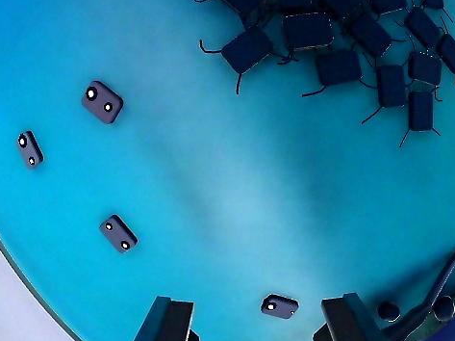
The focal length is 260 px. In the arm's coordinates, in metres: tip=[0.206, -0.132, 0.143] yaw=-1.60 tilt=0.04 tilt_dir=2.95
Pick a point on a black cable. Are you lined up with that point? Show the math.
Black cable: pixel (407, 324)
Where the gripper would land: (253, 248)
Error right in the picture ≈ 0.084 m
Error up in the picture ≈ -0.042 m
Picture right, in the arm's axes = (cos(yaw), sin(yaw)) = (cos(-1.60), sin(-1.60)) = (-0.029, -1.000)
Picture up, in the arm's axes = (-sin(yaw), cos(yaw)) = (1.000, -0.029)
Move = error right · picture right + error up · picture up = 0.084 · (-0.029, -1.000) + (-0.042) · (1.000, -0.029) = (-0.044, -0.083) m
Goal = tip + move = (0.206, -0.132) + (-0.044, -0.083) = (0.162, -0.215) m
Distance to move = √((-0.044)² + (-0.083)²) = 0.094 m
Lined up (within 0.02 m)? 0.094 ≥ 0.02, so no
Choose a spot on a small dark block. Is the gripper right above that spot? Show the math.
Small dark block: pixel (270, 308)
Where the gripper would land: (253, 248)
Error right in the picture ≈ 0.010 m
Error up in the picture ≈ -0.037 m
Picture right, in the arm's axes = (cos(yaw), sin(yaw)) = (cos(-1.60), sin(-1.60)) = (-0.029, -1.000)
Picture up, in the arm's axes = (-sin(yaw), cos(yaw)) = (1.000, -0.029)
Move = error right · picture right + error up · picture up = 0.010 · (-0.029, -1.000) + (-0.037) · (1.000, -0.029) = (-0.037, -0.009) m
Goal = tip + move = (0.206, -0.132) + (-0.037, -0.009) = (0.169, -0.141) m
Distance to move = √((-0.037)² + (-0.009)²) = 0.038 m
Lined up (within 0.02 m)? 0.038 ≥ 0.02, so no
